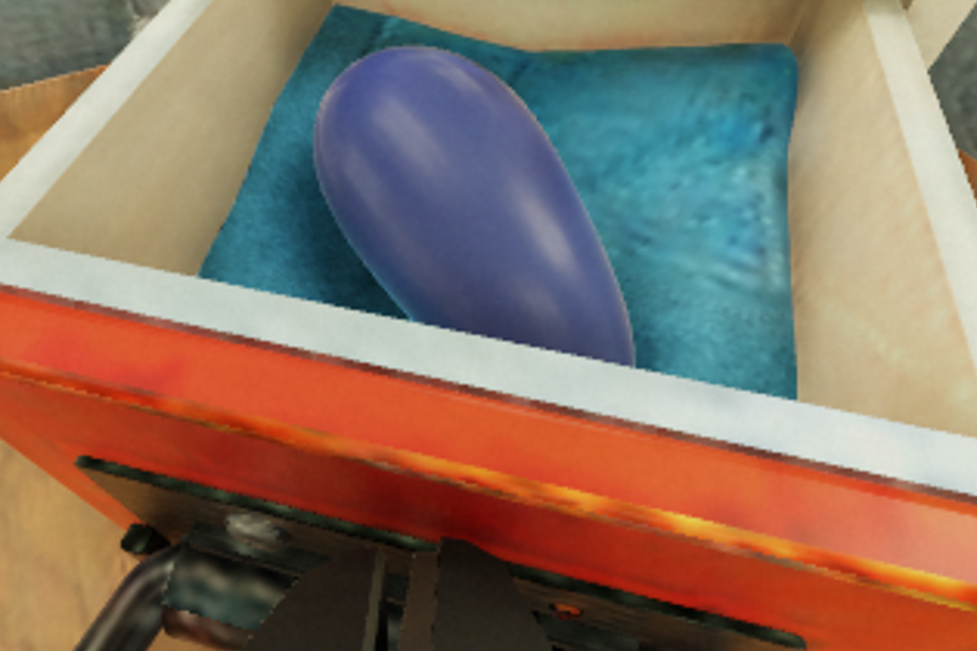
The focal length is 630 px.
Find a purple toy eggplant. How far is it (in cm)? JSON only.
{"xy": [460, 212], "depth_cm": 9.4}
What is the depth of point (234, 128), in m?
0.117
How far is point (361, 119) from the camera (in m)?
0.102
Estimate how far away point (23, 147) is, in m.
0.211
